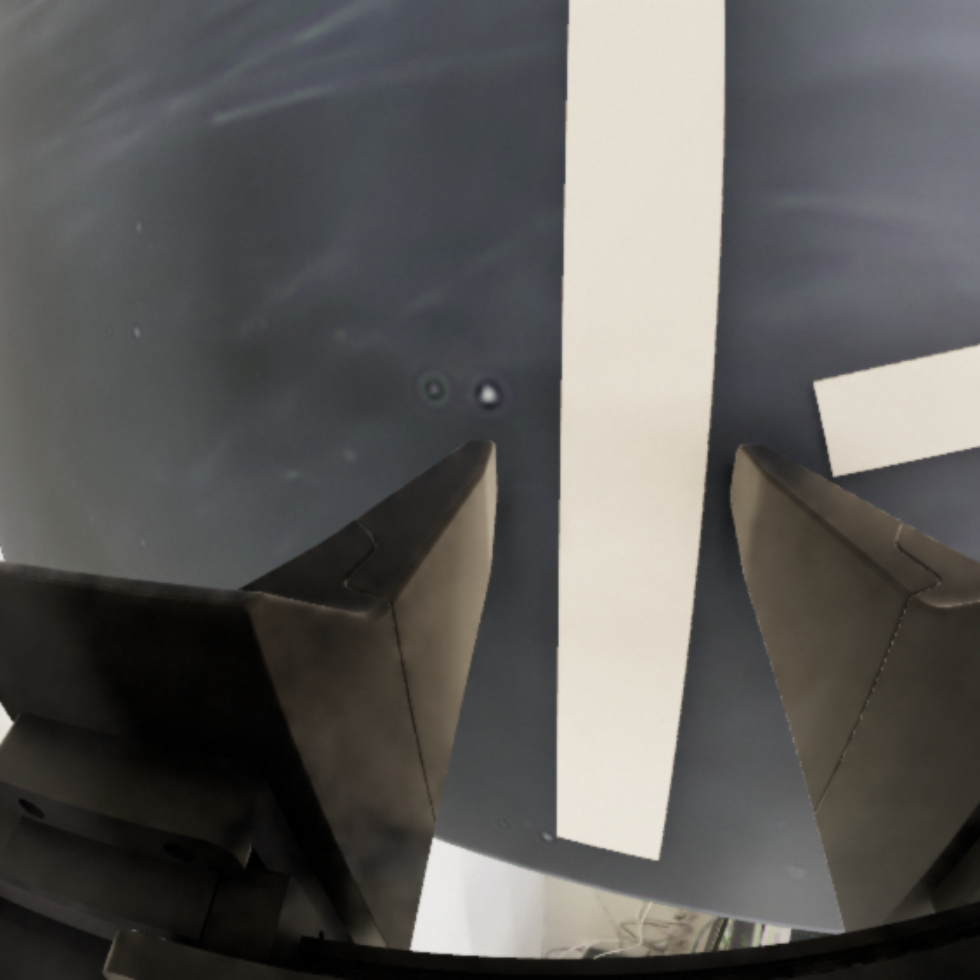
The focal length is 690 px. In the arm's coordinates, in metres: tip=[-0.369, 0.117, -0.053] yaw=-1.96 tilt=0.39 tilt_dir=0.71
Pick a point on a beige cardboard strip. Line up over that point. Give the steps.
Beige cardboard strip: at (639, 250)
Going straight down, the gripper lands at: (632, 454)
Gap right in the picture: about 0.000 m
Gap up in the picture: about 0.035 m
Picture right, in the arm's axes = (cos(yaw), sin(yaw)) = (cos(-1.96), sin(-1.96)) = (-0.379, -0.925)
Picture up, in the arm's axes = (-sin(yaw), cos(yaw)) = (0.925, -0.379)
Move = gap right * picture right + gap up * picture up = 0.000 * (-0.379, -0.925) + 0.035 * (0.925, -0.379) = (0.032, -0.013) m
New position = tip + move = (-0.369, 0.117) + (0.032, -0.013) = (-0.337, 0.104) m
Length of the move = sqrt(0.032^2 + (-0.013)^2) = 0.035 m
Lined up before moving (within 0.02 m)? 0.035 >= 0.02, so no
